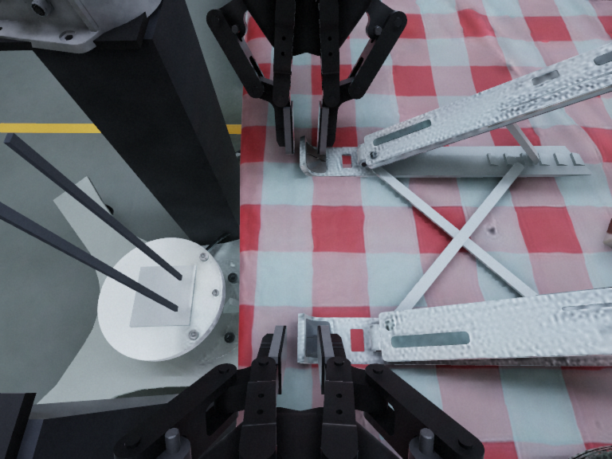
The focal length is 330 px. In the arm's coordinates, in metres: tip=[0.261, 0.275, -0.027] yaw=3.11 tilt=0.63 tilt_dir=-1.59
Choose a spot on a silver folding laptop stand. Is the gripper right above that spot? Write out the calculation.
Silver folding laptop stand: at (384, 155)
Where the gripper would land: (302, 345)
Error right in the picture ≈ 0.065 m
Error up in the picture ≈ 0.140 m
Picture right, in the arm's axes = (cos(yaw), sin(yaw)) = (cos(3.11), sin(3.11)) = (-1.000, 0.032)
Picture up, in the arm's axes = (-sin(yaw), cos(yaw)) = (-0.032, -1.000)
Move = error right · picture right + error up · picture up = 0.065 · (-1.000, 0.032) + 0.140 · (-0.032, -1.000) = (-0.069, -0.138) m
Goal = tip + move = (0.261, 0.275) + (-0.069, -0.138) = (0.192, 0.137) m
Length of the move = √((-0.069)² + (-0.138)²) = 0.154 m
Lined up (within 0.02 m)? 0.154 ≥ 0.02, so no
